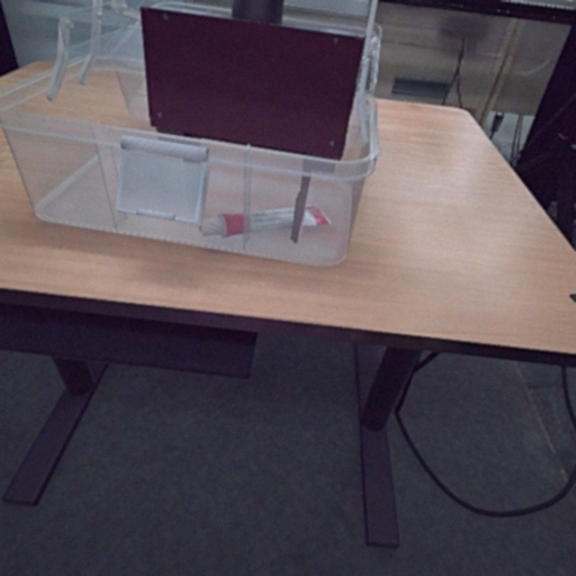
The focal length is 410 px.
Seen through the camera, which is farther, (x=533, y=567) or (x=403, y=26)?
(x=403, y=26)

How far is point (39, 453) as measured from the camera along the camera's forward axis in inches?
31.50

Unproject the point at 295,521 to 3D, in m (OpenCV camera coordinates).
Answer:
(0.014, 0.438, 0.774)

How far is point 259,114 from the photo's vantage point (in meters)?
0.319

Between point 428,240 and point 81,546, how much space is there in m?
0.764

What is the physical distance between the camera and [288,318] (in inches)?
12.57

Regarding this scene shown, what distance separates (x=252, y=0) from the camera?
28.1cm

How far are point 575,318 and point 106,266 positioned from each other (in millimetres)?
399

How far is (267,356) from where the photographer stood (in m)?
1.057

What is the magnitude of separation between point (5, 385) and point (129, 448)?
0.342 metres

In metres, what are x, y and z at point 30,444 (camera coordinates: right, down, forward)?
(-0.522, 0.319, 0.837)

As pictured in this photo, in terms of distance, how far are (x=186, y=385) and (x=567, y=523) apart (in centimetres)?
84.1

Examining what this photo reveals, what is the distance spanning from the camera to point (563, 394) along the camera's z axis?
104.9cm

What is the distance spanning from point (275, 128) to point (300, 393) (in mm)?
761

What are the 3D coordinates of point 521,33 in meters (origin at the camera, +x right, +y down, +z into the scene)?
(0.828, -0.904, 1.462)

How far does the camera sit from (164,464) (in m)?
0.832

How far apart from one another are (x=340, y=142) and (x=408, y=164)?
0.272m

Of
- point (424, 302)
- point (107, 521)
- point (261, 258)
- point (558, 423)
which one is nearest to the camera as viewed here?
point (424, 302)

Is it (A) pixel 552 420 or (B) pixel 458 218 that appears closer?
(B) pixel 458 218

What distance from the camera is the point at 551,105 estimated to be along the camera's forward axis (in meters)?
1.412

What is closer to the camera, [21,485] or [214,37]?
[214,37]

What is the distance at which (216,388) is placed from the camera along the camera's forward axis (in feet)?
3.191

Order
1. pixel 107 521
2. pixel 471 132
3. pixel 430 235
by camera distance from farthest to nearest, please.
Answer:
pixel 107 521, pixel 471 132, pixel 430 235
